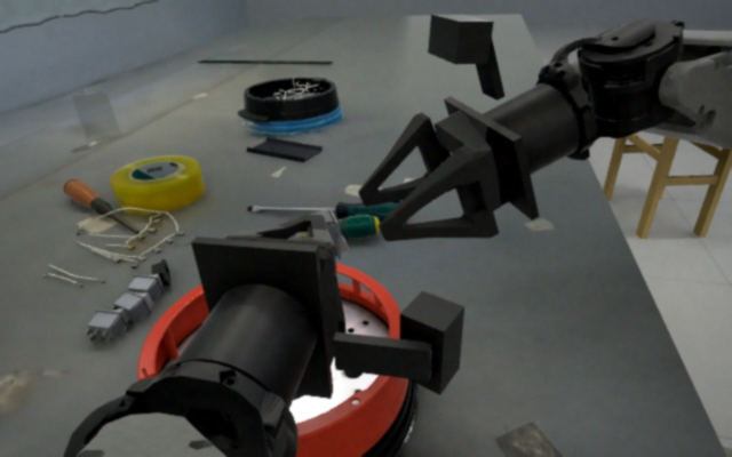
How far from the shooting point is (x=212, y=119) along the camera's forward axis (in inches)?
45.82

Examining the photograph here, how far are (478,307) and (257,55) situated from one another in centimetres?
165.1

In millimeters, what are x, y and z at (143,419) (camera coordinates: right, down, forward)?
(-77, 67, 166)

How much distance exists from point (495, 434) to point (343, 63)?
1.502m

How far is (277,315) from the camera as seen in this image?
0.230 m

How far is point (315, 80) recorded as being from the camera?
1.163 metres

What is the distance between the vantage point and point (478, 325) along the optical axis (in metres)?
0.502

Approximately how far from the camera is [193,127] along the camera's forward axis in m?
1.115

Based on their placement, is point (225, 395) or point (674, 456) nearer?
point (225, 395)

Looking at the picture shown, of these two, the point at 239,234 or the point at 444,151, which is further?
the point at 444,151

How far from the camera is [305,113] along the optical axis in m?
1.035

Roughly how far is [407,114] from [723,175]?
118.8 centimetres

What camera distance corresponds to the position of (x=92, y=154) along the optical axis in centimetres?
98.3

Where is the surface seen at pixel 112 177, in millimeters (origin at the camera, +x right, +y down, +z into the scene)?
(-404, -81, 760)

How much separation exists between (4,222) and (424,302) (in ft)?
2.550

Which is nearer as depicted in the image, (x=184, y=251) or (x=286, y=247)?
(x=286, y=247)

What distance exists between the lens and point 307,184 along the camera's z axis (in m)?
0.819

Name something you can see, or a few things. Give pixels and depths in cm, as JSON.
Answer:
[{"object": "yellow tape roll", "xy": [164, 179], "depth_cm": 74.5}, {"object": "grey rocker switch", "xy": [110, 323], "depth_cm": 49.3}, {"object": "black plastic channel", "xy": [308, 150], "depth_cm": 95.3}, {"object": "orange handled screwdriver", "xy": [74, 191], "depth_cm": 76.8}, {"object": "black round tub", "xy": [319, 101], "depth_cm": 104.5}, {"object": "clear rectangular sheet", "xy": [88, 113], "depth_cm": 101.7}]
